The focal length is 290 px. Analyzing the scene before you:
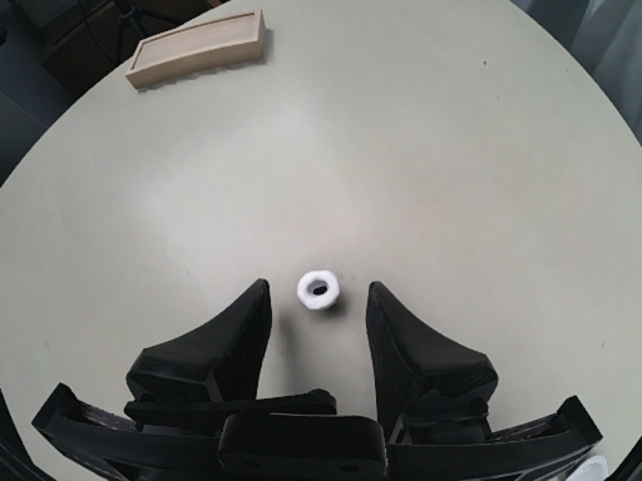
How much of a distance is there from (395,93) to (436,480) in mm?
196

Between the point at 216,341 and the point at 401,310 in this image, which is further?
the point at 401,310

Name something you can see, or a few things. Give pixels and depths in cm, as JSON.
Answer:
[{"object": "white hollow cylinder", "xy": [327, 277], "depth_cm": 12.1}, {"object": "wooden box", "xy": [167, 60], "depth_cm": 16.2}]

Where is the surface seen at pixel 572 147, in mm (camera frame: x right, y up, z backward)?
(200, 74, -159)

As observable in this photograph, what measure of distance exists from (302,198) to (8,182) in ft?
1.098

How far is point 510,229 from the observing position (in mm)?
147

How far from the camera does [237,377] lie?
0.232ft

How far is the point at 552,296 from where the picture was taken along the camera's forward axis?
5.39 inches

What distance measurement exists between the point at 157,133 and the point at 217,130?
0.160 ft

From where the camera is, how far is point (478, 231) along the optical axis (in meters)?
0.148

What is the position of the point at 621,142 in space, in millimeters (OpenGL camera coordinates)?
(297, 97, -161)

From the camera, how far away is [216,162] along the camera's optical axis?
16.2cm

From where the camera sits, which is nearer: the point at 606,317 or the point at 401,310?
the point at 401,310

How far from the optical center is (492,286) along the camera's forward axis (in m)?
0.141

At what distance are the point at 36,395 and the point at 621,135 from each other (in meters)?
0.588

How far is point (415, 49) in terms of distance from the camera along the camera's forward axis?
0.589 feet

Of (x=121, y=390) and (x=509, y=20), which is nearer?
(x=121, y=390)

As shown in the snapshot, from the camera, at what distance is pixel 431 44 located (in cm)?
18.1
